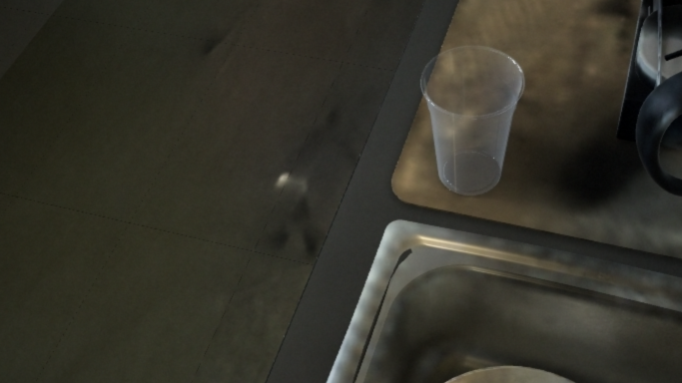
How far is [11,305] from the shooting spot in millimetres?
1817

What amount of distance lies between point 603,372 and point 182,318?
1.118 meters

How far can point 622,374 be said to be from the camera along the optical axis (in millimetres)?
789

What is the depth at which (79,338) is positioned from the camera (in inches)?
68.91

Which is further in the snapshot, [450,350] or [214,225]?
[214,225]

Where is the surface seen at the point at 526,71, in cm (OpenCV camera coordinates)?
(19.2, -12.5, 89.4)

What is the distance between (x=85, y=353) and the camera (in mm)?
1727

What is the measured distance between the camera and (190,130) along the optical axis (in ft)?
6.854

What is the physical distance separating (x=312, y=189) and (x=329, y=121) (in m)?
0.209

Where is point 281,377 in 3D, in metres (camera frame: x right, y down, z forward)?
(-0.049, 0.152, 0.706)

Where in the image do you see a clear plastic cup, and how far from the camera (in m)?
(468, 105), 0.795 m

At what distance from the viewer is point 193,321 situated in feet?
5.742

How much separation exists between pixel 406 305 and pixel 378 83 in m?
1.423

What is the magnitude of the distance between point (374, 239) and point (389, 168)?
0.086 metres

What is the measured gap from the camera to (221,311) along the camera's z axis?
5.770ft

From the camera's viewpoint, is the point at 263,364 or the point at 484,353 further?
the point at 263,364

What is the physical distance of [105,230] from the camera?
6.295ft

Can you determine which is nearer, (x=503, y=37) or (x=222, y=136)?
(x=503, y=37)
